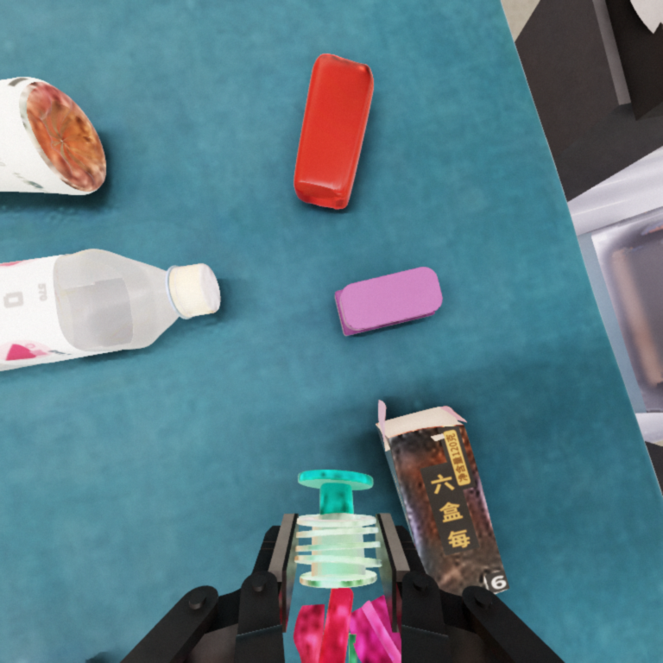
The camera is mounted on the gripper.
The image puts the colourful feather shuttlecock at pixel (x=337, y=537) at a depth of 125 mm.
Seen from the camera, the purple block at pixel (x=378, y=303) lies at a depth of 179 mm.
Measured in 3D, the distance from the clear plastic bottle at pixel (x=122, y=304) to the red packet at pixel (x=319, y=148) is 157 mm.
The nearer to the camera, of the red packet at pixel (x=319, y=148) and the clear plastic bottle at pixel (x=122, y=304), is the clear plastic bottle.
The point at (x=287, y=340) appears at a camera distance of 216 mm.
